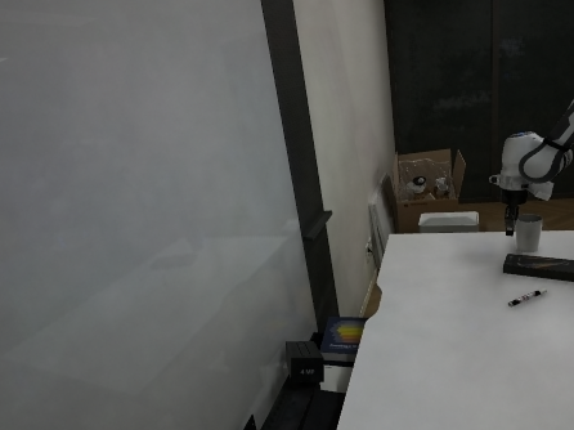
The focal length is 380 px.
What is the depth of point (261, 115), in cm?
123.6
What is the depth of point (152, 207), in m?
0.78
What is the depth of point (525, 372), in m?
0.92
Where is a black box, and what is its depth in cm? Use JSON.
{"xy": [305, 355], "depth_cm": 117.9}
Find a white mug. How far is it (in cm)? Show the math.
Pixel: (529, 241)
Edge pixels: (524, 252), (530, 213)
Size in the image = √((530 - 524)² + (252 - 213)²) = 39 px
Real size ≈ 15.0 cm
Depth = focal length × real size / size in the image = 380 × 15.0 / 39 = 146.2 cm
